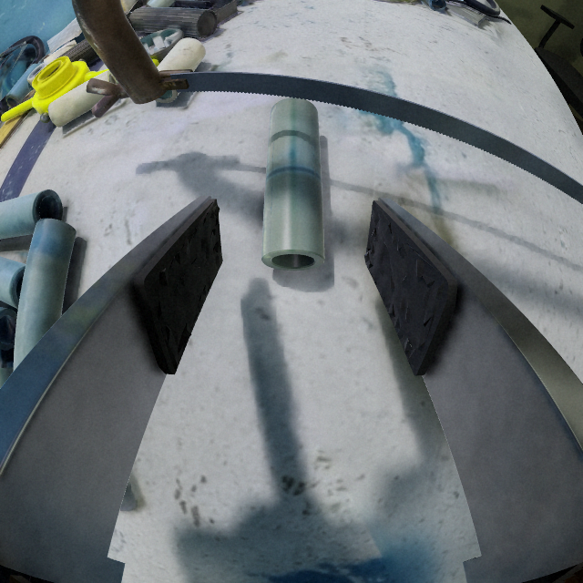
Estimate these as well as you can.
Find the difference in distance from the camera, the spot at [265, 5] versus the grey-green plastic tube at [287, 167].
3.0 in
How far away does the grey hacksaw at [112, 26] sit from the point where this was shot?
2.3 in
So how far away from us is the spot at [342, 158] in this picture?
5.4 in
